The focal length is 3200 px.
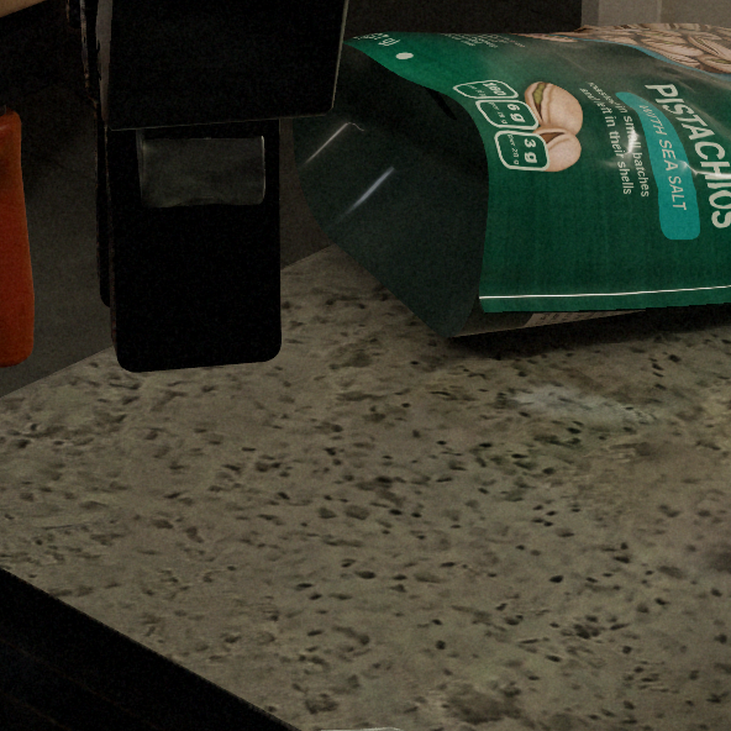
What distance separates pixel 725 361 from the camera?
751mm

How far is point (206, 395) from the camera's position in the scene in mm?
731

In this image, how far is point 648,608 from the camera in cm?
65.4

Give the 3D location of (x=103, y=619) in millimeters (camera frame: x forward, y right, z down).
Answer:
(647, -53, 51)

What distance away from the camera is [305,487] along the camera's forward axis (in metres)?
0.695

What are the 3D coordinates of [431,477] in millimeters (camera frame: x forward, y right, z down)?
(700, 14, 24)

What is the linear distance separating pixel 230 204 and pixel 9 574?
0.154m

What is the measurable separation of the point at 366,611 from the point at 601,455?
8.5 cm

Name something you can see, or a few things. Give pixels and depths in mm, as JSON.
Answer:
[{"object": "green packet", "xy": [716, 200], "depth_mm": 766}]

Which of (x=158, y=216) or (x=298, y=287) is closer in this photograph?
(x=158, y=216)

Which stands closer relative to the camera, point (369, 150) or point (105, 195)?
point (105, 195)

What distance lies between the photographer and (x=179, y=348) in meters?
0.418

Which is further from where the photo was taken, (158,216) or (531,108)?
(531,108)

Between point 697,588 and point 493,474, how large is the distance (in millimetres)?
61

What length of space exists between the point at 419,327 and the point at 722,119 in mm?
97

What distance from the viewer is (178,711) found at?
507 mm

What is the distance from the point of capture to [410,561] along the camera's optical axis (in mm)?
669

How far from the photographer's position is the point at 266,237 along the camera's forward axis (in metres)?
0.414
